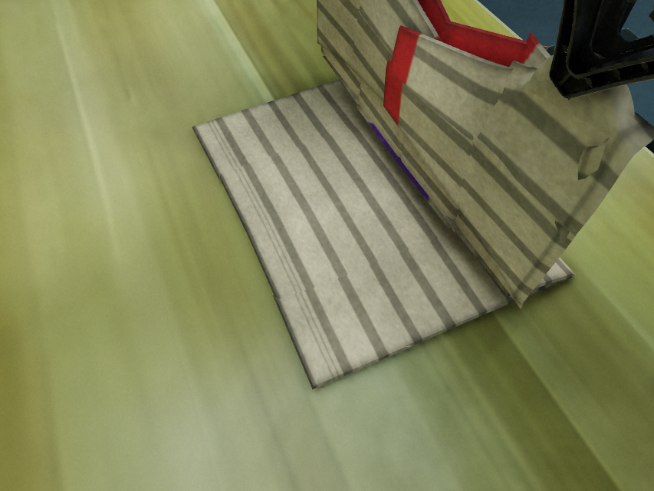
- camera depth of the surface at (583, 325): 33 centimetres
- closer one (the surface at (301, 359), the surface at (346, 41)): the surface at (301, 359)
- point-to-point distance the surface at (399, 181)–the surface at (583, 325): 17 centimetres
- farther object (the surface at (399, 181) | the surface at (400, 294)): the surface at (399, 181)
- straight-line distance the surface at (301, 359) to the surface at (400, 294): 8 centimetres
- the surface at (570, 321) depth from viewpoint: 33 centimetres
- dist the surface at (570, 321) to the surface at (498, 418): 9 centimetres
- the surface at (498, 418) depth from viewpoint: 30 centimetres
